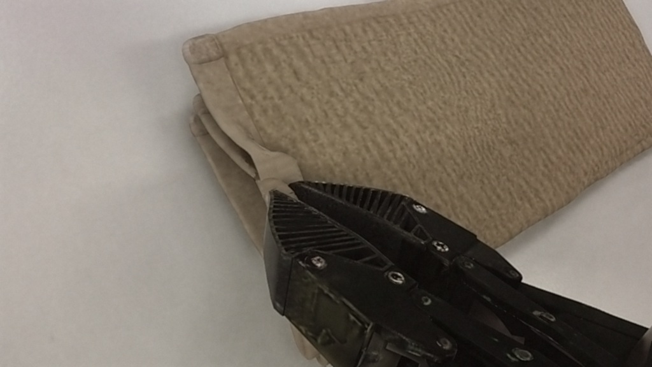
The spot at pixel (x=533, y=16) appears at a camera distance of 30.2 centimetres.
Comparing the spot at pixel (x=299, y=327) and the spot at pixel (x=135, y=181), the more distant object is the spot at pixel (x=135, y=181).
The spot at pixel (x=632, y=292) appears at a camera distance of 30.1 centimetres.
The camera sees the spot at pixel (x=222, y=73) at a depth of 19.0 centimetres.
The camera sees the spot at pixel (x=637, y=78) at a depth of 33.6 centimetres.
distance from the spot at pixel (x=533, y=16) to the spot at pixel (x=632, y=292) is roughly 22.5 centimetres
